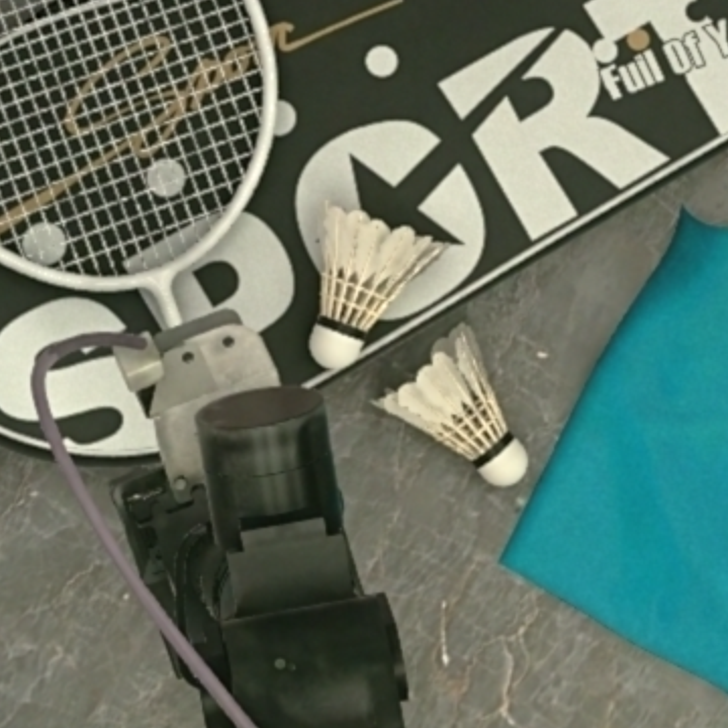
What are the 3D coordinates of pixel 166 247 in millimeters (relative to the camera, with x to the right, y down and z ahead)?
(-102, -60, 2072)

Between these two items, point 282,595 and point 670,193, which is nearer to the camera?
point 282,595

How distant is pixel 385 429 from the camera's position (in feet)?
6.91

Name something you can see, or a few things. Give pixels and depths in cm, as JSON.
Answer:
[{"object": "badminton racket", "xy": [150, 282], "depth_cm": 205.0}, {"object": "teal cloth", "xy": [708, 472], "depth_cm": 210.2}, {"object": "white shuttlecock", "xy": [449, 383], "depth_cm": 206.1}]

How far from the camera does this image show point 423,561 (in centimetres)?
209.5

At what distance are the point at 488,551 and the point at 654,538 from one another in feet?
0.29

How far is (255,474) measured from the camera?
1.69 meters

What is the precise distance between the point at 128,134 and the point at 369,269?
0.15 m

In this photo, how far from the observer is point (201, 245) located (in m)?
2.06

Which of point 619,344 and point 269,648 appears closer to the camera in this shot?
point 269,648

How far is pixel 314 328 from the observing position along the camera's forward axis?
2052mm

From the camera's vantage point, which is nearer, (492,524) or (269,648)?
(269,648)

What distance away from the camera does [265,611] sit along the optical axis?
1.69 metres

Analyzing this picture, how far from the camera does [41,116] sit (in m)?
2.08

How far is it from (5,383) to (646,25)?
1.271ft

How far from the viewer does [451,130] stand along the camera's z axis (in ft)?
6.86

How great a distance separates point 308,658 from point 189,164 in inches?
19.54

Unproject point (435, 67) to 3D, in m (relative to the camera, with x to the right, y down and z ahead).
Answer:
(0.038, -0.156, 2.096)
